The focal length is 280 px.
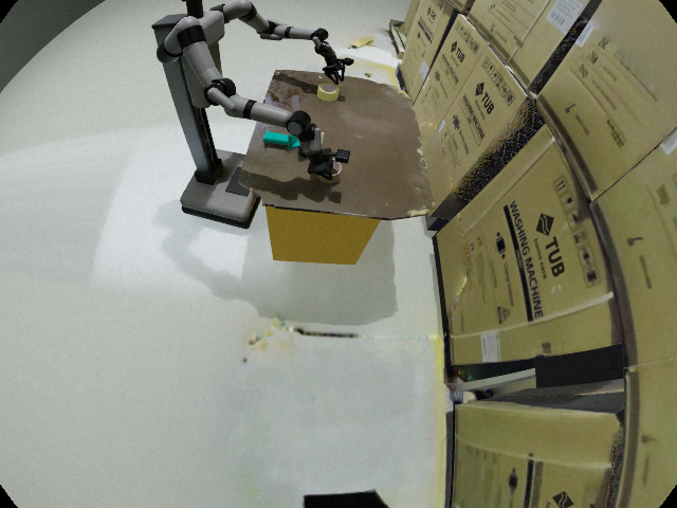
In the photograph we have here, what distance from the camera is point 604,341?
54.6 cm

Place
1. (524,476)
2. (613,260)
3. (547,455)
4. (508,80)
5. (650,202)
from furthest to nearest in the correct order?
(508,80)
(524,476)
(547,455)
(613,260)
(650,202)

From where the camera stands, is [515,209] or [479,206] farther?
[479,206]

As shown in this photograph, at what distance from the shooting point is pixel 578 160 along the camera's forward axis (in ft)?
2.176

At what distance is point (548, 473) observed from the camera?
0.551 m

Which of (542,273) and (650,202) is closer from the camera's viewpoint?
(650,202)

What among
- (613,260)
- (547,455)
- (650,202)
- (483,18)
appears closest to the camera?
(650,202)

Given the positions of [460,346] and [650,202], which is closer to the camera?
[650,202]

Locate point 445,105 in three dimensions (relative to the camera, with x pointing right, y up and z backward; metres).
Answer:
(0.694, 0.960, -1.558)

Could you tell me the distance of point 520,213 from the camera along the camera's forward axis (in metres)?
0.981

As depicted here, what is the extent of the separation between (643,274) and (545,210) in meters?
0.478

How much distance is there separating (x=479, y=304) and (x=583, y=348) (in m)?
0.604

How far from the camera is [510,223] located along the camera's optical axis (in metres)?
1.044

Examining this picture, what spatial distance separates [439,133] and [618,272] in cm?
140.4

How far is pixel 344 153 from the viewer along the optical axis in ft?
2.813

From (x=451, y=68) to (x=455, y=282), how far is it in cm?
136.1

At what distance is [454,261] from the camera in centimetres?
146.6

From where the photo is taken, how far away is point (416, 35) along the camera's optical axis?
202.2cm

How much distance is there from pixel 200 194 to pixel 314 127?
105.6cm

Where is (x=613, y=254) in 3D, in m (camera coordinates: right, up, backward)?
(0.785, -0.002, -0.535)

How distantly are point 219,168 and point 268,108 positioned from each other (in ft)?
3.267

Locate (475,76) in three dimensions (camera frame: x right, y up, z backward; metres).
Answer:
(0.752, 0.972, -1.208)

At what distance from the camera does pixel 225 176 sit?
1.620m
